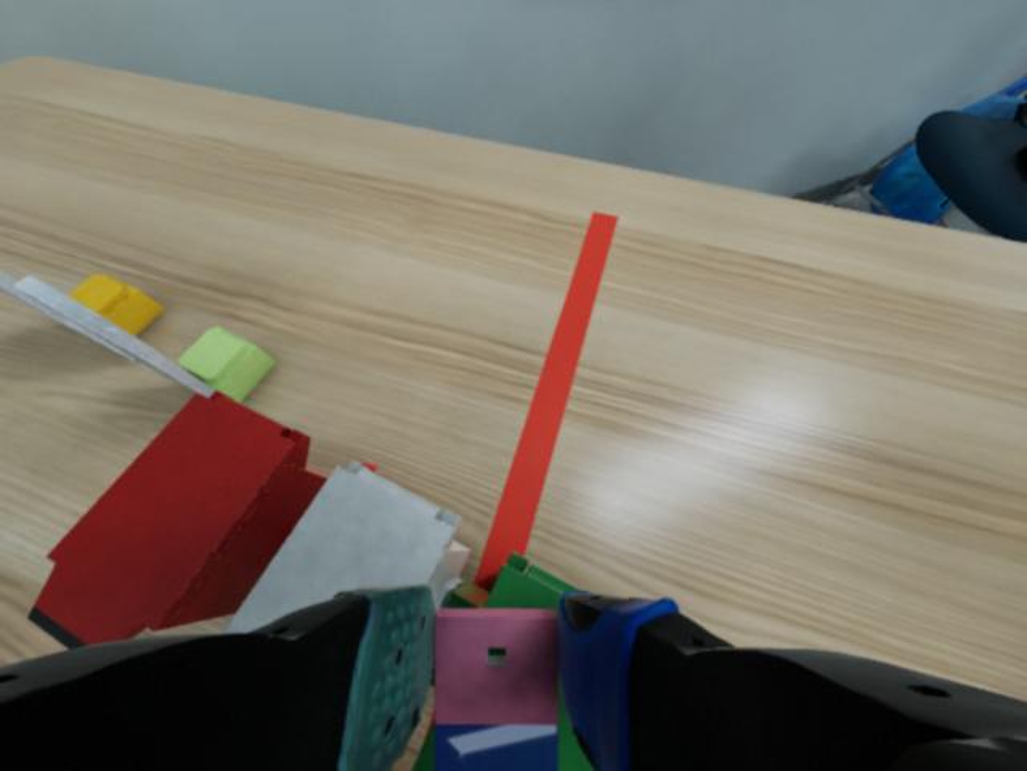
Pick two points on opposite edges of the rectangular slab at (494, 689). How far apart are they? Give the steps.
Real size ~ 2.6 cm
Edges: (435, 689), (558, 689)
Apparent size = 558 - 435 = 123 px
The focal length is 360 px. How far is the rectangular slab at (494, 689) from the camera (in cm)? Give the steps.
Distance = focal length * real size / apparent size = 360 * 2.6 / 123 = 7.6 cm
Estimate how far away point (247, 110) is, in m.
0.345
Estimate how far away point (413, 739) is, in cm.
14.9
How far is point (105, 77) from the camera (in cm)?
37.0
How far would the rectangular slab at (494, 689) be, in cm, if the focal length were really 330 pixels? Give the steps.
Distance = focal length * real size / apparent size = 330 * 2.6 / 123 = 7.0 cm
